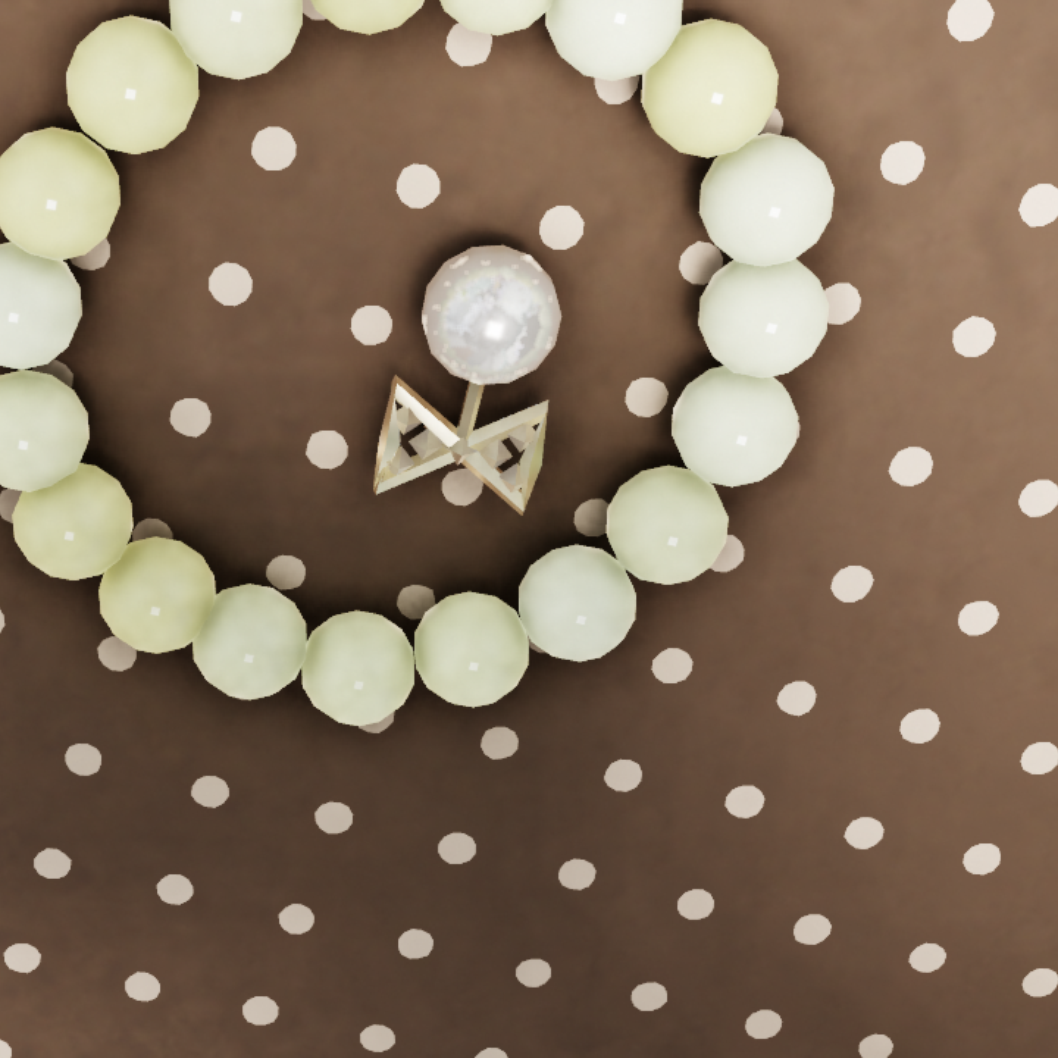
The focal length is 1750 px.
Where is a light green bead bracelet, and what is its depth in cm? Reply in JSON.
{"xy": [647, 528], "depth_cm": 14.6}
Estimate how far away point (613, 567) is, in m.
0.150
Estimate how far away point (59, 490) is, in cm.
14.6
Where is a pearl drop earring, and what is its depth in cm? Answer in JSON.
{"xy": [475, 312], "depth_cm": 13.6}
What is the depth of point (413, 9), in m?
0.130
